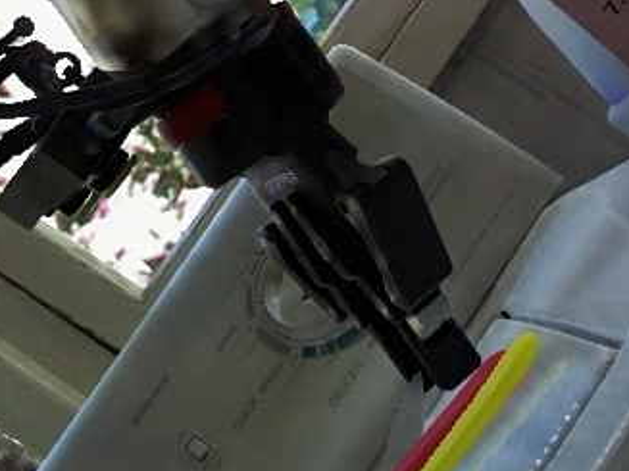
1. Could you estimate how much farther point <125, 433> is from the camera than point <452, 333>? Tell me briefly.
By about 29.9 centimeters.
2. What depth would a depth sensor at the camera report for point <351, 172>? Tell me briefly.
About 54.3 centimeters.
3. How far do you reckon point <472, 39> is from point <452, 333>? Tell me briefly.
That's roughly 60.0 centimeters.
4. Work out how far point <135, 118> is from point <351, 172>. Tell me briefly.
8.9 centimeters
5. Camera-to-point <578, 229> range? Tell me briefly.
65.3 centimeters from the camera.
6. Estimate how far from the lens point <135, 118> is. Tell me briefly.
Approximately 55.4 centimeters.
7. As seen in the photo, which lies farther from the camera: point <545, 177> or point <472, 39>? Tell me briefly.
The more distant is point <472, 39>.
